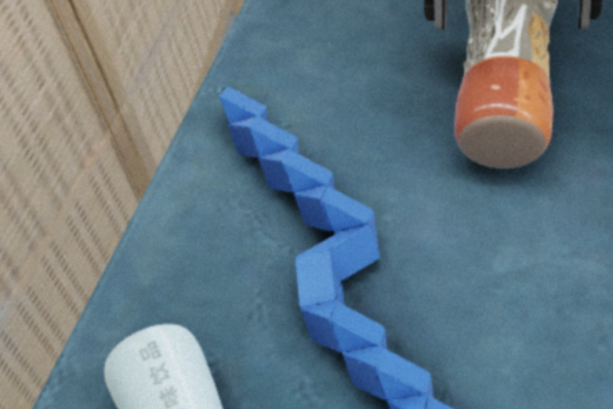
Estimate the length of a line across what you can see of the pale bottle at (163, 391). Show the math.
Real size ≈ 5.6 cm
Edge pixels: (117, 407), (211, 376)
Size in pixels = √((211 − 117)² + (407 − 376)²) = 99 px
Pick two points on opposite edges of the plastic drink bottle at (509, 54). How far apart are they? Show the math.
Real size ≈ 5.3 cm
Edge pixels: (466, 53), (549, 56)
Size in pixels = √((549 − 466)² + (56 − 53)²) = 83 px
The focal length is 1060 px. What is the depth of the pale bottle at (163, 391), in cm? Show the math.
Distance from the camera = focal length × real size ÷ size in pixels = 1060 × 5.6 ÷ 99 = 60.0 cm
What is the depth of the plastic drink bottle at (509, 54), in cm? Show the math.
Distance from the camera = focal length × real size ÷ size in pixels = 1060 × 5.3 ÷ 83 = 67.7 cm
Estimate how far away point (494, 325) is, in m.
0.633
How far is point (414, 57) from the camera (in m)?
0.768
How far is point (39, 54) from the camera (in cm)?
122.1
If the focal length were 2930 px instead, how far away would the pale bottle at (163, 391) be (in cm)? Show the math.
Distance from the camera = focal length × real size ÷ size in pixels = 2930 × 5.6 ÷ 99 = 165.7 cm
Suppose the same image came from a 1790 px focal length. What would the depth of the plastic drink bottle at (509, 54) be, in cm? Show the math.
Distance from the camera = focal length × real size ÷ size in pixels = 1790 × 5.3 ÷ 83 = 114.3 cm
